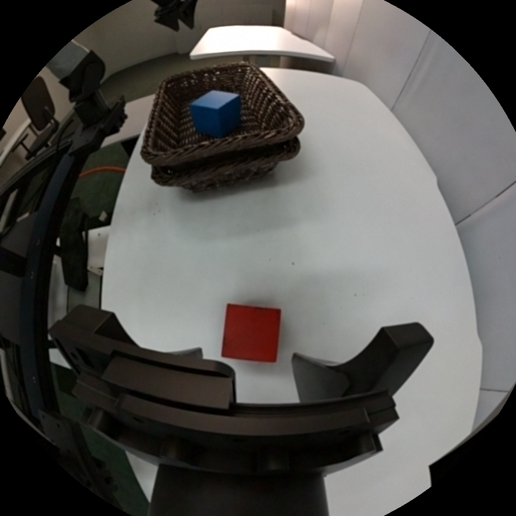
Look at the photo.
Camera distance of the dark brown wicker basket seen at (255, 164)? A rough figure will do.
Answer:
21 centimeters
Before the grasp: does the red cube seen at (257, 324) fit within a 3.2 centimeters grip aperture? Return a boolean.
Answer:
false
Report the depth value at the blue cube seen at (215, 115). A rough figure will do.
Answer:
20 centimeters
How far do you reckon the dark brown wicker basket seen at (255, 164) is from the blue cube seen at (215, 115)? A rough figure will do.
Answer:
9 centimeters
